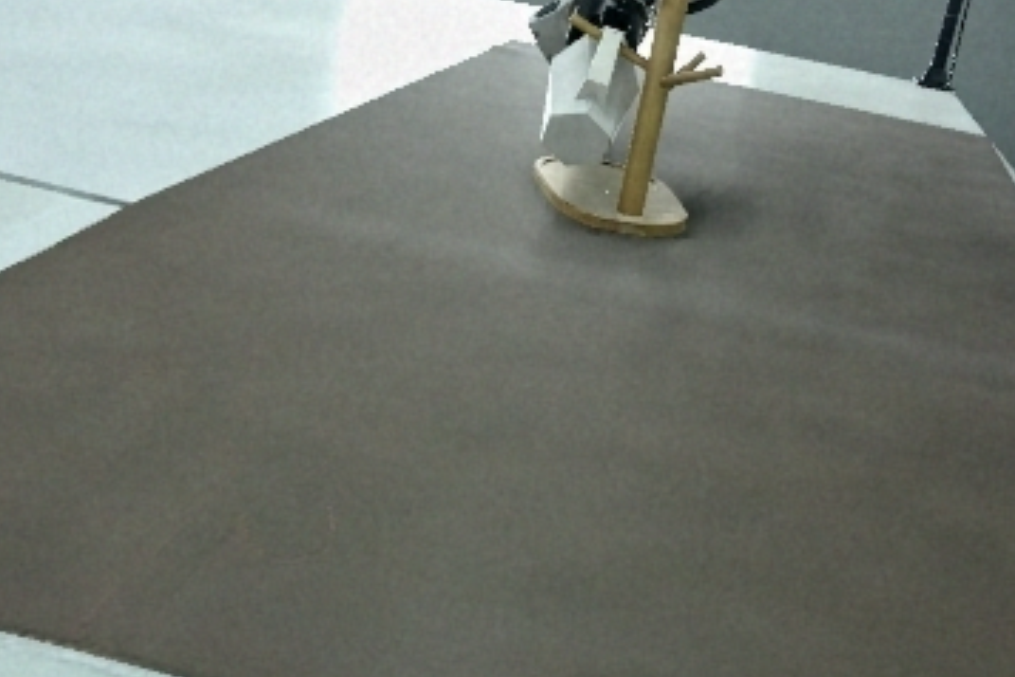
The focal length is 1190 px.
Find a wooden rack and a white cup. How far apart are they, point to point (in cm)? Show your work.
Wooden rack: at (624, 211), depth: about 109.3 cm
White cup: at (589, 86), depth: about 102.1 cm
Gap in the image plane: about 11.2 cm
Depth gap = 109.3 - 102.1 = 7.2 cm
Straight-line distance = sqrt(gap in the image plane^2 + depth gap^2) = sqrt(11.2^2 + 7.2^2) = 13.3 cm
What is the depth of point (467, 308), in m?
0.847
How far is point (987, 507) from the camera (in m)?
0.691
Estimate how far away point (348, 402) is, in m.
0.688
